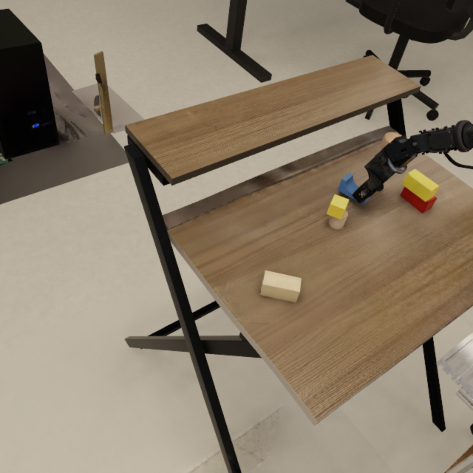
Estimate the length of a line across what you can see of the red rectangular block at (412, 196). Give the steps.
True size ≈ 6.6 cm
Opposite edges: (402, 191), (432, 206)
Size in pixels = √((432 - 402)² + (206 - 191)²) = 34 px
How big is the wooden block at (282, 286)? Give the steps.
True size ≈ 6.2 cm
Opposite edges: (261, 282), (299, 290)
Size in pixels = √((299 - 261)² + (290 - 282)²) = 39 px
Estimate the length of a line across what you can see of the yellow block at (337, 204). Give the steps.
True size ≈ 4.0 cm
Opposite edges: (333, 217), (341, 196)
Size in pixels = √((341 - 333)² + (217 - 196)²) = 22 px
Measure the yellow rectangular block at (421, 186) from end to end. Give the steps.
True size ≈ 6.7 cm
Opposite edges: (406, 175), (434, 195)
Size in pixels = √((434 - 406)² + (195 - 175)²) = 34 px
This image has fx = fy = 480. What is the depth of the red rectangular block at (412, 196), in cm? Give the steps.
Distance from the camera = focal length × true size / size in pixels = 480 × 6.6 / 34 = 93.2 cm
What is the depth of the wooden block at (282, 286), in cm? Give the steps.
Distance from the camera = focal length × true size / size in pixels = 480 × 6.2 / 39 = 76.3 cm
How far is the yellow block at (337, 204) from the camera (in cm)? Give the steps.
Distance from the camera = focal length × true size / size in pixels = 480 × 4.0 / 22 = 87.3 cm
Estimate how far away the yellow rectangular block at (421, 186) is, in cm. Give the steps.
Distance from the camera = focal length × true size / size in pixels = 480 × 6.7 / 34 = 94.6 cm
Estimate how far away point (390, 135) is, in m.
1.06
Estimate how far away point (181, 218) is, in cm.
87.7
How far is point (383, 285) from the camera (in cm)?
83.3
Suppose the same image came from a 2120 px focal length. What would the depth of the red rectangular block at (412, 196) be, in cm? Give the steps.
Distance from the camera = focal length × true size / size in pixels = 2120 × 6.6 / 34 = 411.5 cm
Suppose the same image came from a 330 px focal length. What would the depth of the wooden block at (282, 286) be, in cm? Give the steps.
Distance from the camera = focal length × true size / size in pixels = 330 × 6.2 / 39 = 52.5 cm
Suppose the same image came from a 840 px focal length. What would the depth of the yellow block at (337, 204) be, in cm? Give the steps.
Distance from the camera = focal length × true size / size in pixels = 840 × 4.0 / 22 = 152.7 cm
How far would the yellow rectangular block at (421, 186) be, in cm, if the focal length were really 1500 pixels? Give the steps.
Distance from the camera = focal length × true size / size in pixels = 1500 × 6.7 / 34 = 295.6 cm
